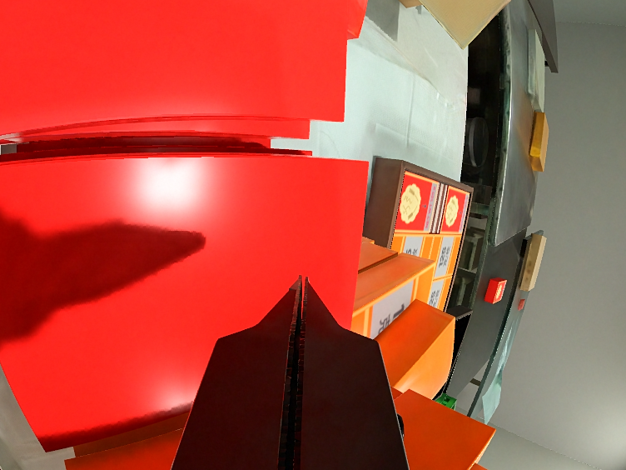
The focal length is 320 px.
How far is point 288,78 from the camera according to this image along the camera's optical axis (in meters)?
0.107

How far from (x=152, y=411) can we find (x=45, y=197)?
8.3cm

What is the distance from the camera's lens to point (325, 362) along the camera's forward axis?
4.1 cm

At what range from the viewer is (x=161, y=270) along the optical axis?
0.302ft

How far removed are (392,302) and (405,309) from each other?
3.1 cm

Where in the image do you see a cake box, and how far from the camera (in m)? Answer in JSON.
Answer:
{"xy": [453, 221], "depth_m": 0.651}

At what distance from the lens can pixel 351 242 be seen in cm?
15.0

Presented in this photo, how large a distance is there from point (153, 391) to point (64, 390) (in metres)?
0.033

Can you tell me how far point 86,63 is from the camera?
6.4 centimetres

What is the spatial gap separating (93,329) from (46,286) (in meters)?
0.020

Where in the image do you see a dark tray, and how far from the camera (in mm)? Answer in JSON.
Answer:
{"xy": [384, 234], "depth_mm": 490}

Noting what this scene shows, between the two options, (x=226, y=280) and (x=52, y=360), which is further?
(x=226, y=280)

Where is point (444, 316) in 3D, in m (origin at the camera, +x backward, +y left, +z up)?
(-0.284, -0.124, -0.077)

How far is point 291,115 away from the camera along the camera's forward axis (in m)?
0.112

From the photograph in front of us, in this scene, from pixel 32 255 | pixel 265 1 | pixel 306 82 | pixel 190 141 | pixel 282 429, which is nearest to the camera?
pixel 282 429

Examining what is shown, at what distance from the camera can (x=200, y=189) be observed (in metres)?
0.095

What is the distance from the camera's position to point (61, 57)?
0.058m

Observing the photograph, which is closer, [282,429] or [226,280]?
[282,429]

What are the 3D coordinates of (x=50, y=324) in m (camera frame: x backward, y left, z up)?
(-0.070, 0.076, -0.026)
